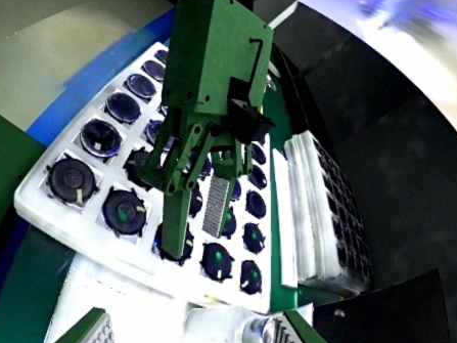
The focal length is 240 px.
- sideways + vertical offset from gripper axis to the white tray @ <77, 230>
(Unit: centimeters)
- Left 11.1 centimeters, up 1.3 centimeters.
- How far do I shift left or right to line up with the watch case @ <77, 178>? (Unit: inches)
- Left 4.7 inches.
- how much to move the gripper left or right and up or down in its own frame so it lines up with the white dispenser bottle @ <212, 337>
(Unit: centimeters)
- Right 1.3 centimeters, down 10.9 centimeters.
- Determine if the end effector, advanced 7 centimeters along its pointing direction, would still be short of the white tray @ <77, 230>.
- Yes.
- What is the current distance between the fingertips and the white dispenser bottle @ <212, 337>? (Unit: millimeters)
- ~186 millimeters.
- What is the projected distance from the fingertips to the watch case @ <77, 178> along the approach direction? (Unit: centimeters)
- ~13.9 centimeters.
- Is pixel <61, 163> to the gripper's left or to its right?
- Left.
